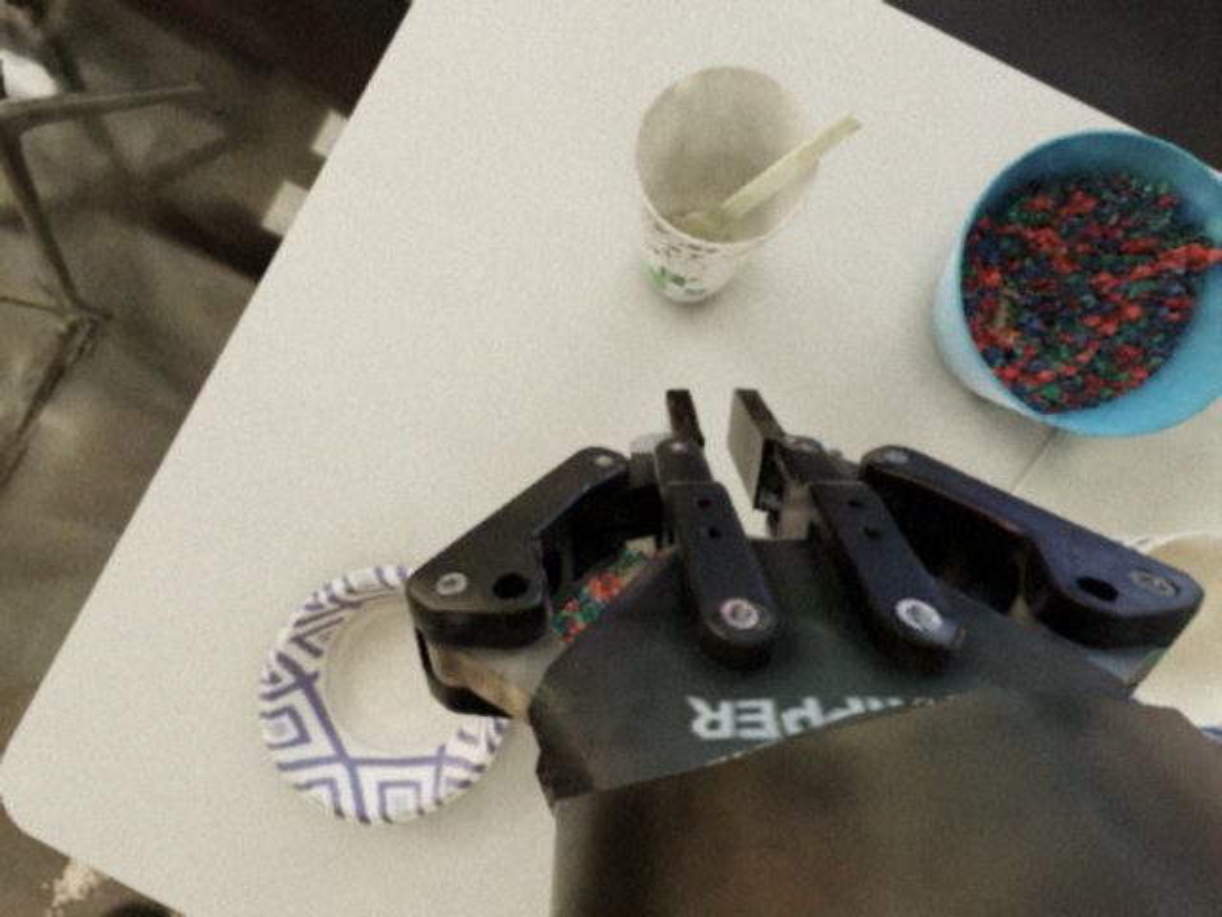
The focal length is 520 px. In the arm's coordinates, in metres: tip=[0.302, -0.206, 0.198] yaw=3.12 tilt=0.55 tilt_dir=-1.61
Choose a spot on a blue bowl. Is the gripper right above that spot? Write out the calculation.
Blue bowl: at (1188, 369)
Going straight down, the gripper lands at: (653, 448)
Gap right in the image ≈ 0.313 m
Gap up in the image ≈ 0.046 m
Image right, in the arm's axes = (cos(yaw), sin(yaw)) = (cos(3.12), sin(3.12)) = (-1.000, 0.022)
Image up, in the arm's axes = (-sin(yaw), cos(yaw)) = (-0.022, -1.000)
Move = gap right × image right + gap up × image up = 0.313 × (-1.000, 0.022) + 0.046 × (-0.022, -1.000) = (-0.314, -0.039) m
Goal = tip + move = (0.302, -0.206) + (-0.314, -0.039) = (-0.012, -0.245) m
Distance to move = √((-0.314)² + (-0.039)²) = 0.316 m
Lined up (within 0.02 m)? 0.316 ≥ 0.02, so no
